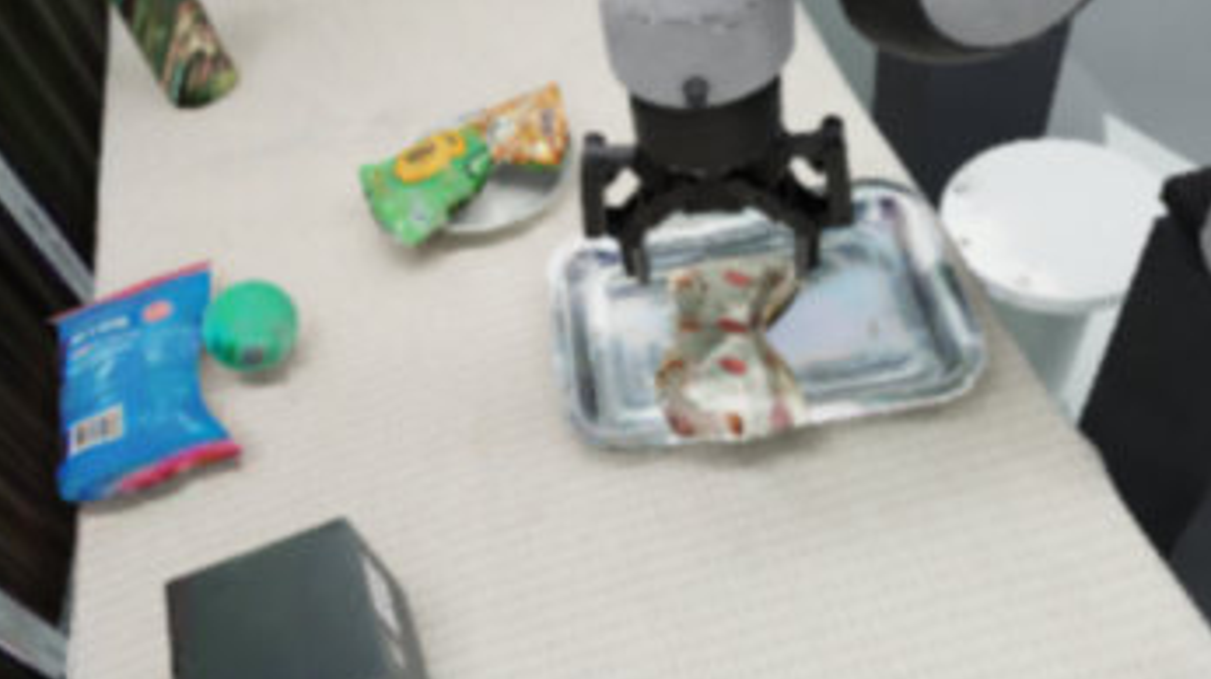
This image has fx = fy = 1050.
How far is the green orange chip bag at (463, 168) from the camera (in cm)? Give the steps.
Physical span ≈ 16.9 cm
Edge pixels: (371, 212), (566, 120)
Span in pixels = √((566 - 371)² + (212 - 120)²) = 216 px
Distance = focal length × physical span / span in pixels = 1050 × 16.9 / 216 = 82.2 cm
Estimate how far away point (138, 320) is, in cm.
76.2
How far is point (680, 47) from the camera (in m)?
0.443
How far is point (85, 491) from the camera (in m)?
0.692
